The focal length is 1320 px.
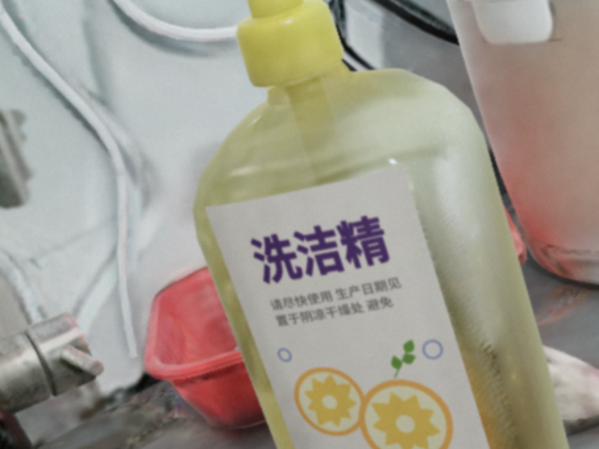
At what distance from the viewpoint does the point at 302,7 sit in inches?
18.90

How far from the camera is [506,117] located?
723 millimetres

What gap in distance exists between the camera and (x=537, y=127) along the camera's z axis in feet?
2.304

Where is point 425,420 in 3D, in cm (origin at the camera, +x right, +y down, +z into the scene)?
(4.7, 7.3, 48.6)

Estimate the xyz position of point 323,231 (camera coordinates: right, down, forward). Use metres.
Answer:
(0.008, 0.002, 0.466)

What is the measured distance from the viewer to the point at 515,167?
74.0 centimetres

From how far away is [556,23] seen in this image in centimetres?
66.2

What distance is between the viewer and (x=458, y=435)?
1.596 ft

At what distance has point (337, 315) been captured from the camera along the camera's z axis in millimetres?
478

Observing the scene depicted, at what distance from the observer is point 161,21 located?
0.771 meters
